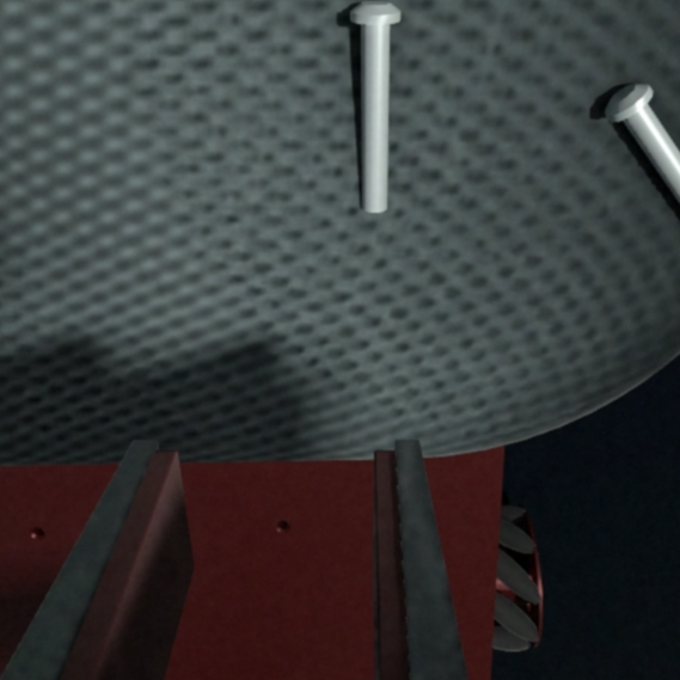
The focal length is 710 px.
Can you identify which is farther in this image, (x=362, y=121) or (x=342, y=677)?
(x=342, y=677)

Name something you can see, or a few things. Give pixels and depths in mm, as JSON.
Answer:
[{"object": "metal screw", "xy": [377, 40], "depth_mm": 111}]

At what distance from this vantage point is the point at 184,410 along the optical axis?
0.506 feet

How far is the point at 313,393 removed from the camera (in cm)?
15.1

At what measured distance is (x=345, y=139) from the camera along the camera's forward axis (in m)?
0.124

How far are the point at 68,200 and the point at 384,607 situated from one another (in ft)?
0.313

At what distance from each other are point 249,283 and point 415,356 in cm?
3.7

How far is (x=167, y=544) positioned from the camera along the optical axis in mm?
98

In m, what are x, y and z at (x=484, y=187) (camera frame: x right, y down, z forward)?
(0.026, -0.028, 0.127)

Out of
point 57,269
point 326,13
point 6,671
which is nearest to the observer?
point 6,671

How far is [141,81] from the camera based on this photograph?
0.122 m

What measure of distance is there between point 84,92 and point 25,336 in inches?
2.07

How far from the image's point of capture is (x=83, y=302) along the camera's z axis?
14.3cm

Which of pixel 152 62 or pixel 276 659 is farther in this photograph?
pixel 276 659

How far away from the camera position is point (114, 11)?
0.116 meters

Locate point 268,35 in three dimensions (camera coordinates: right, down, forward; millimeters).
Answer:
(-12, -51, 117)

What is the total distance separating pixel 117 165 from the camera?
12.9 cm

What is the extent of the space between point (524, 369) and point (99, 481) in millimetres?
474
